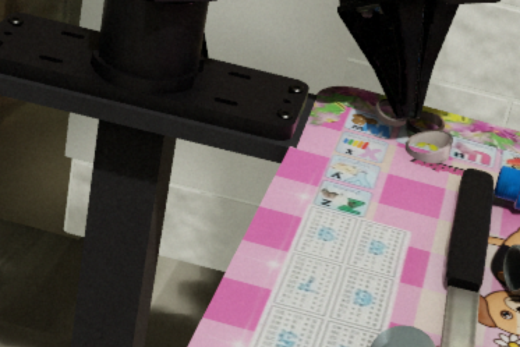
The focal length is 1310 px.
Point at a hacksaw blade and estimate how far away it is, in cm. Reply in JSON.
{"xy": [464, 303], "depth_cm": 67.6}
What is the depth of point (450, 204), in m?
0.772
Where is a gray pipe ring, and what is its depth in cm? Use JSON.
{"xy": [445, 140], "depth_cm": 82.6}
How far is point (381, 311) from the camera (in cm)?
66.0
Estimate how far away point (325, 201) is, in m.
0.743
